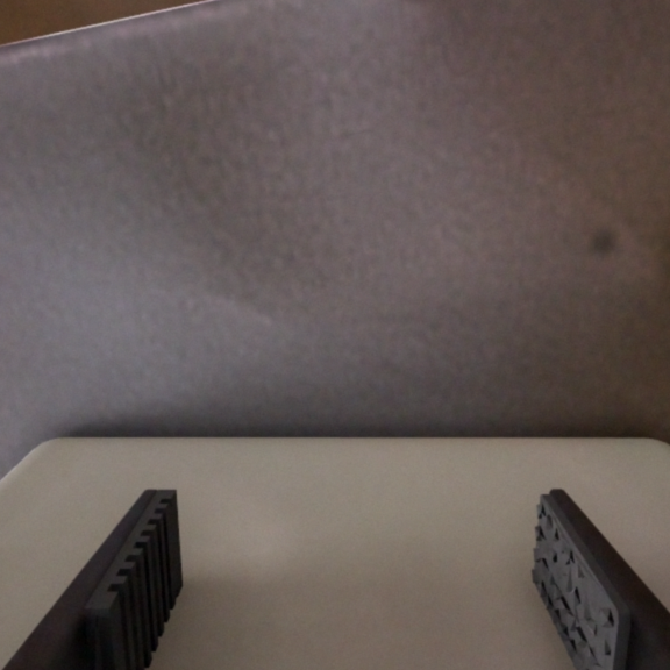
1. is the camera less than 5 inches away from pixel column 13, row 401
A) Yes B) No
B
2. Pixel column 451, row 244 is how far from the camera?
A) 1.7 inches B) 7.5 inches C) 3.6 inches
B
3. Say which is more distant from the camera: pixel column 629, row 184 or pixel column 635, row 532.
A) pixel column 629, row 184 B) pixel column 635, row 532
A
